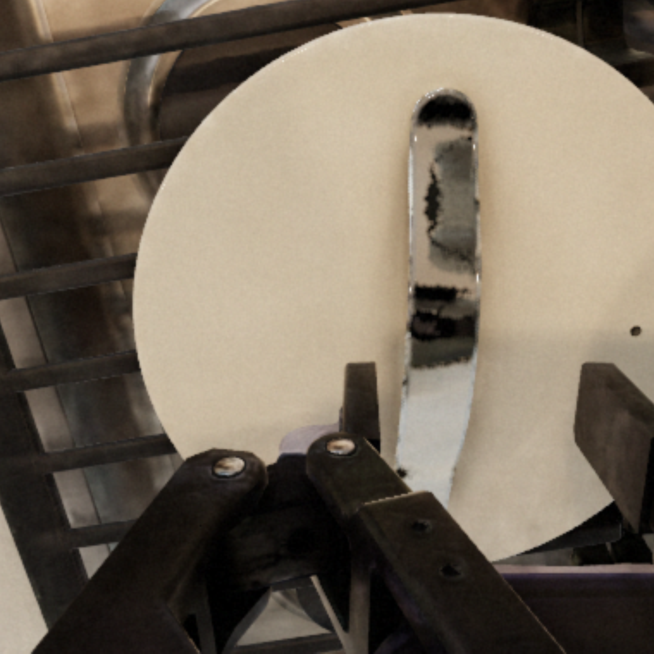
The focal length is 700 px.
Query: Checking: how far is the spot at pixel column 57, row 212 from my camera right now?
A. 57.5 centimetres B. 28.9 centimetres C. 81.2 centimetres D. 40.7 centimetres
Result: B
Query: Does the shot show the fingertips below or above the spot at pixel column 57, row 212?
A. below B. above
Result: A
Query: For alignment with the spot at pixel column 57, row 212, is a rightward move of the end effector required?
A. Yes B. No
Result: B
